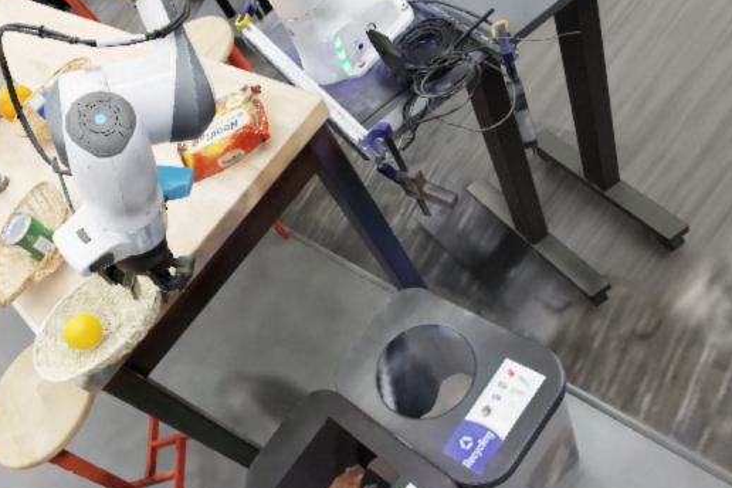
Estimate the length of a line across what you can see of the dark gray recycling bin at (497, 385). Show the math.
Real size ≈ 28.3 cm
Opposite edges: (430, 462), (516, 333)
Apparent size = √((516 - 430)² + (462 - 333)²) = 155 px
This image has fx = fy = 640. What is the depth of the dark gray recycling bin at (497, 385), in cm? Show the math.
Distance = focal length × real size / apparent size = 640 × 28.3 / 155 = 116.9 cm
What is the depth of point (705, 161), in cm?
172.1
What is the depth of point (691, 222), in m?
1.659
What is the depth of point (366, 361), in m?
1.291
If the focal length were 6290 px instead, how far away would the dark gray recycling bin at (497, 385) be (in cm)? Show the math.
Distance = focal length × real size / apparent size = 6290 × 28.3 / 155 = 1148.4 cm
